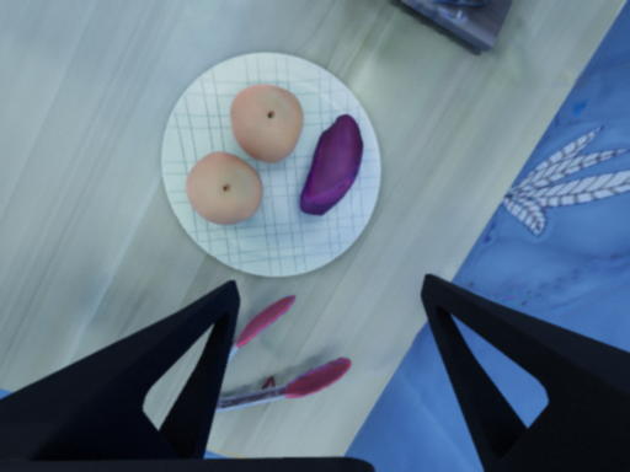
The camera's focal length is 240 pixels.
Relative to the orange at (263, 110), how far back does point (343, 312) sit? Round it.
12 centimeters
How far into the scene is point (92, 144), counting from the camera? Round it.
26 centimeters
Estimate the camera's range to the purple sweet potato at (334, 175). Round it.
25 centimeters
